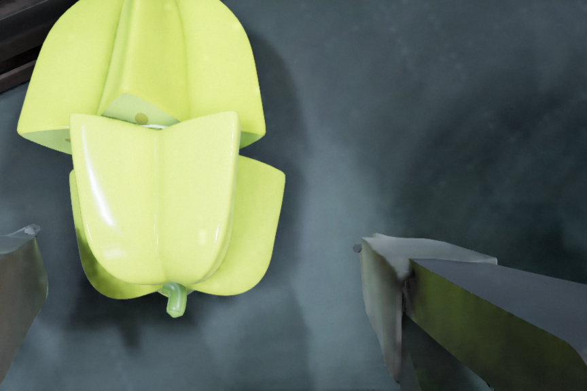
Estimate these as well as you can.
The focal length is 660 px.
1. Determine whether the surface at 431,3 is within 3 inches of the end-effector fingertips.
(A) Yes (B) No
B
2. Tell me how far the end effector's fingertips are from the surface at 11,197.
(A) 6.8 inches (B) 2.3 inches (C) 4.0 inches
B
